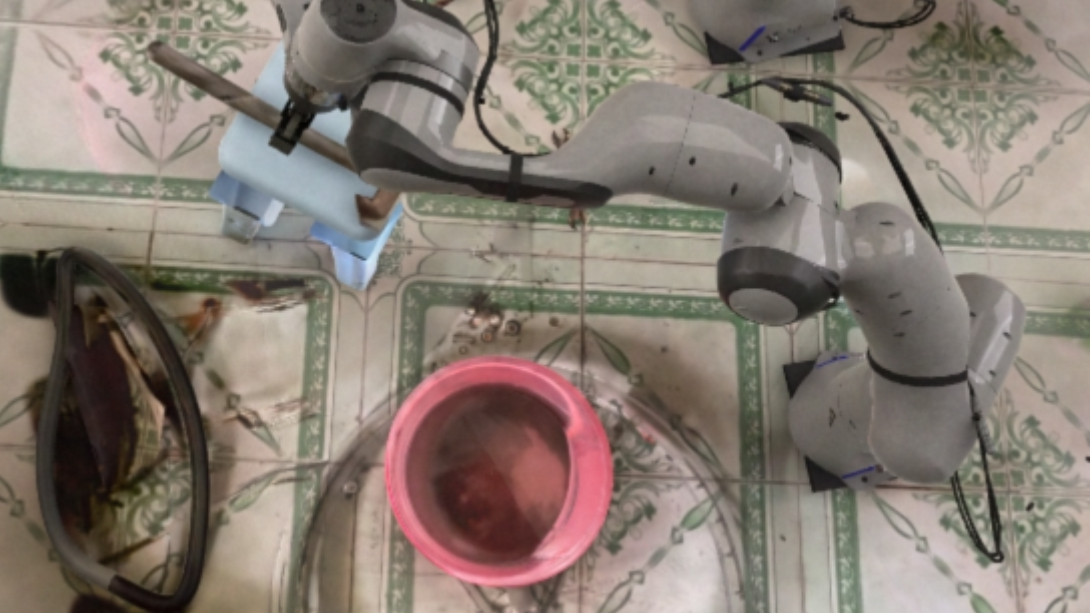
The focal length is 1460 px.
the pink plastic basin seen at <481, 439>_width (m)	0.28
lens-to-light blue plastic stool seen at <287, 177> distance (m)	1.79
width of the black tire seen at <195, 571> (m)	0.21
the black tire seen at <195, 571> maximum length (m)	0.40
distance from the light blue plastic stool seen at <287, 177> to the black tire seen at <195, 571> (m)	0.49
